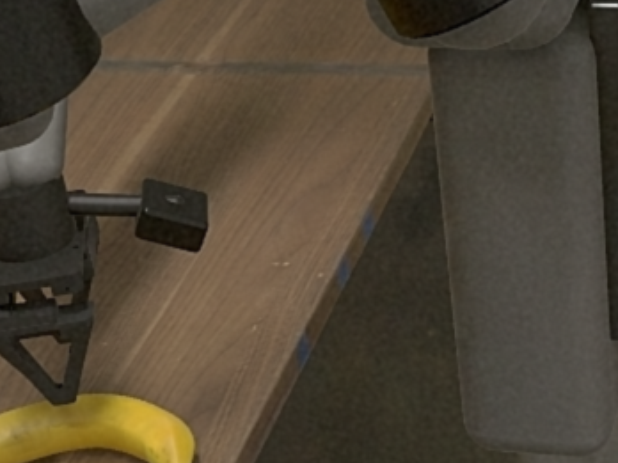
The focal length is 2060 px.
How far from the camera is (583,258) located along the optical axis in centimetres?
116.9

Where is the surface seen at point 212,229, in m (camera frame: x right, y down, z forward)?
(-0.073, -0.001, 1.565)

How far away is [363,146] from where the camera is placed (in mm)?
1653

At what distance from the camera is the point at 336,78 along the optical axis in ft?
5.789

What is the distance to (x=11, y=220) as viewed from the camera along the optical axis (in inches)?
48.23

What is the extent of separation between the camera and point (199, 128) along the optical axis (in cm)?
171.4

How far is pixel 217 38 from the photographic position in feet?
6.120

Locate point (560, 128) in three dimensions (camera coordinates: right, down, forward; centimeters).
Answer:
(13.8, -5.6, 112.6)

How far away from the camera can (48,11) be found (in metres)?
0.808

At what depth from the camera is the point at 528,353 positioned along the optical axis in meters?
1.209

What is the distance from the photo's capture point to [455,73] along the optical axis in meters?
1.127

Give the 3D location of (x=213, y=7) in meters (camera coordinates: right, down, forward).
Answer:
(-0.088, -0.208, 1.924)
